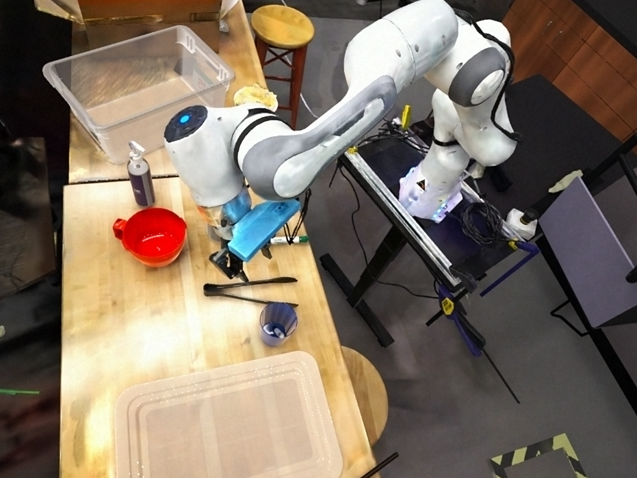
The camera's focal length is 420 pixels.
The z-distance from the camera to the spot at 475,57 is 69.9 cm.
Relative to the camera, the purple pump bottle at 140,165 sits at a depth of 97.4 cm.
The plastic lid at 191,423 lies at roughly 84.7 cm from the camera.
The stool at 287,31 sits 215.0 cm from the camera.
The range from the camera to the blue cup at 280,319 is 99.0 cm.
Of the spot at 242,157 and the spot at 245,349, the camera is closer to the spot at 242,157.
